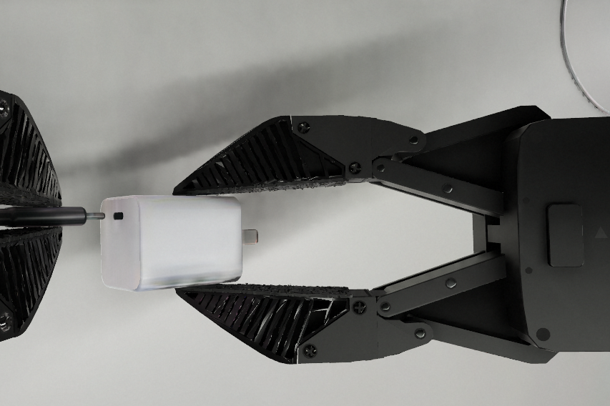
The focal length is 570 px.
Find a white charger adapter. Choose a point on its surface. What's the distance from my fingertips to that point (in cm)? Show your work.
Where the fingertips would meet: pixel (49, 216), depth ≈ 19.9 cm
White charger adapter: pixel (170, 249), depth ≈ 20.8 cm
Forward = object depth - fingertip depth = 20.8 - 19.9 = 0.9 cm
Right of the fingertips ≈ 4.1 cm
Down from the fingertips ≈ 1.2 cm
Straight-line distance = √(forward² + right² + down²) = √(0.9² + 4.1² + 1.2²) = 4.4 cm
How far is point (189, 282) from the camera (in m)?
0.214
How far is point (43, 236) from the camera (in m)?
0.171
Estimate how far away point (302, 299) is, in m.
0.214
